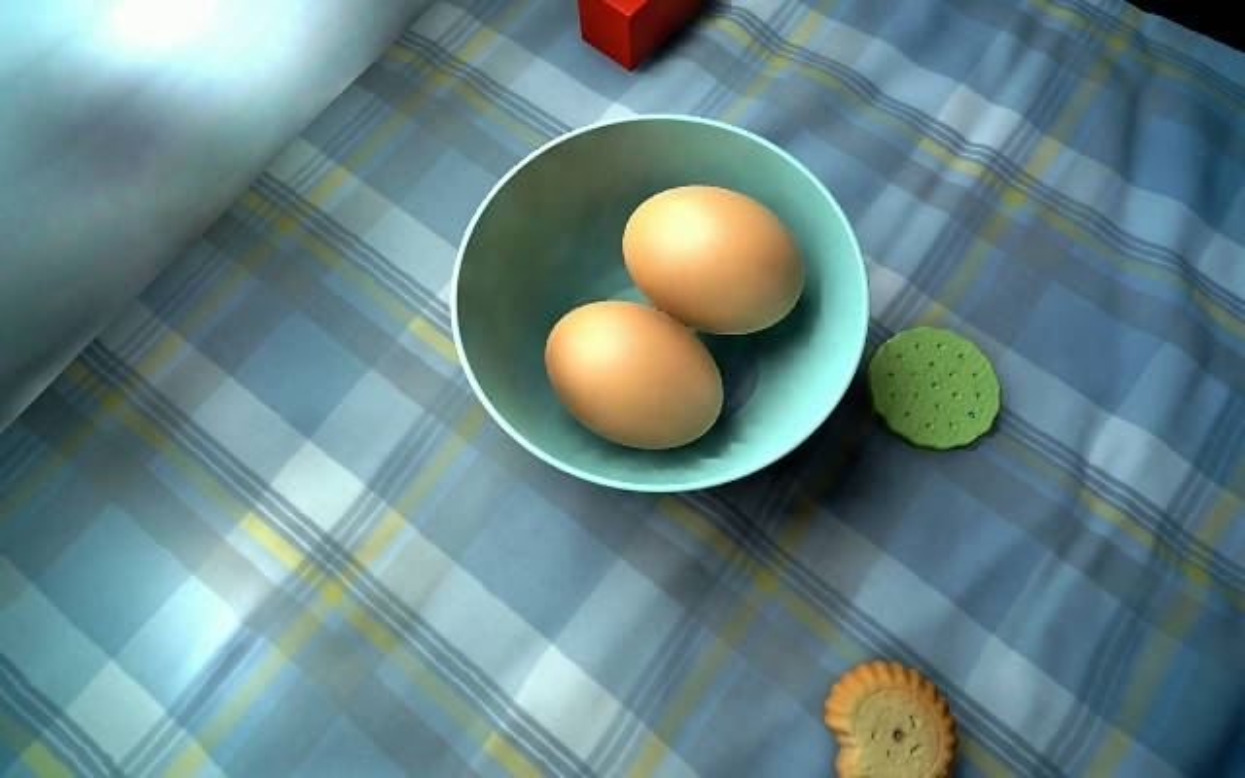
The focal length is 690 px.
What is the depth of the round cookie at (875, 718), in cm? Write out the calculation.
Physical size ≈ 3.7 cm
Opposite edges: (824, 718), (955, 718)
Size in pixels = 955 − 824 = 131 px
Depth = focal length × physical size / size in pixels = 690 × 3.7 / 131 = 19.5 cm
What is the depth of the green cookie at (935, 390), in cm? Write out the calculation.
Physical size ≈ 4.4 cm
Opposite edges: (873, 356), (992, 422)
Size in pixels = √((992 − 873)² + (422 − 356)²) = 136 px
Depth = focal length × physical size / size in pixels = 690 × 4.4 / 136 = 22.3 cm
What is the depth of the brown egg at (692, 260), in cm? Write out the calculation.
Physical size ≈ 5.4 cm
Opposite edges: (624, 260), (803, 260)
Size in pixels = 803 − 624 = 179 px
Depth = focal length × physical size / size in pixels = 690 × 5.4 / 179 = 20.8 cm
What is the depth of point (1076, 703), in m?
0.208
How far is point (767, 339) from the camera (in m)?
0.241
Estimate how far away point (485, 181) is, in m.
0.278
